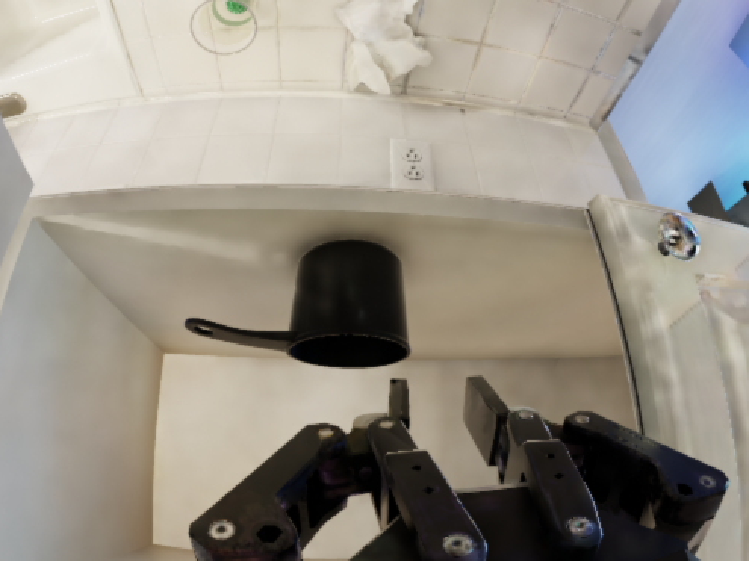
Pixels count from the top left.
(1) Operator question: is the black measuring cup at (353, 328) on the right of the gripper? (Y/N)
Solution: N
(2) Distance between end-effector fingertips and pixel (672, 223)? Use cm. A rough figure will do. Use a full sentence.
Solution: Measured at the fingertips, my distance to pixel (672, 223) is 17 cm.
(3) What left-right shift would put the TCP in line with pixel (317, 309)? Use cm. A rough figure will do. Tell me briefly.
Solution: Measured left/right from the fingertips, pixel (317, 309) sits 5 cm left.
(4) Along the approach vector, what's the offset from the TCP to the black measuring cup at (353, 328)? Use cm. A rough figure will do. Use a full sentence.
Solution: The forward offset of the black measuring cup at (353, 328) from the gripper's fingertips along the approach axis is 5 cm.
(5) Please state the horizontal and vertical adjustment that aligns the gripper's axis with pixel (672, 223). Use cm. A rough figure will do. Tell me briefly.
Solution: You'd move 15 cm right and 8 cm up.
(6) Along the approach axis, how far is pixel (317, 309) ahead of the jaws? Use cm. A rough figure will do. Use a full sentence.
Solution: In the pointing direction, the distance still to close between the jaws and pixel (317, 309) is 7 cm.
